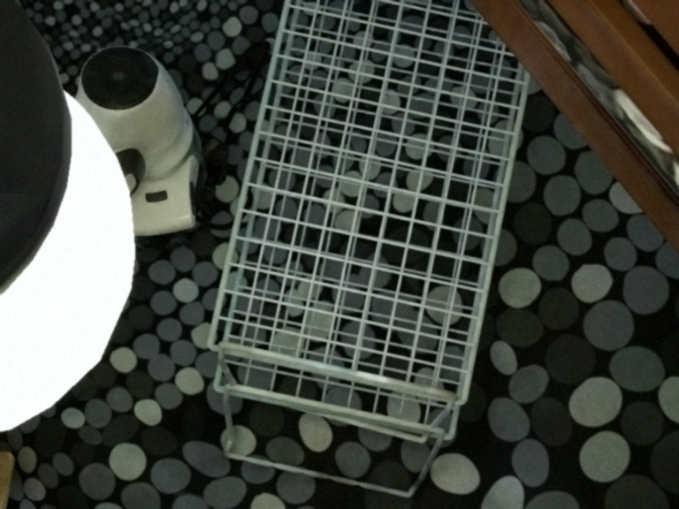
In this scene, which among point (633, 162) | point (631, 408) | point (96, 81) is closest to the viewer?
point (633, 162)

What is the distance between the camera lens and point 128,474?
8.217ft

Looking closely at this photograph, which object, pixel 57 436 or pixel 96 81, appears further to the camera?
pixel 57 436

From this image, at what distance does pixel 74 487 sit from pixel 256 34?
0.555 metres

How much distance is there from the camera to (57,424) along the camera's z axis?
8.308 ft

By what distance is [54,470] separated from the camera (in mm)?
2537

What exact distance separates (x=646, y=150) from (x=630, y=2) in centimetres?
14.7

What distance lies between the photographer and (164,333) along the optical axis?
252.6cm

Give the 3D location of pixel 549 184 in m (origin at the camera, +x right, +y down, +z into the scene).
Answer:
(0.236, -0.079, 2.561)

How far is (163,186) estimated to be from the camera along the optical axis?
7.180 ft

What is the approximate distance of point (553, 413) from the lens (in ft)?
8.218

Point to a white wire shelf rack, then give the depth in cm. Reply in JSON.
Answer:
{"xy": [336, 372], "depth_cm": 214.9}

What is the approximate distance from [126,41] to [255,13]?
5.96 inches

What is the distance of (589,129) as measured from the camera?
74.41 inches

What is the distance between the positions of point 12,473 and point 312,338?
53.7 cm

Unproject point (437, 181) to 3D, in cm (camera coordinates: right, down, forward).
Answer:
(11.0, -8.2, 255.9)

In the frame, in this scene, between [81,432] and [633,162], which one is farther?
[81,432]

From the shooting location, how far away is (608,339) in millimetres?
2526
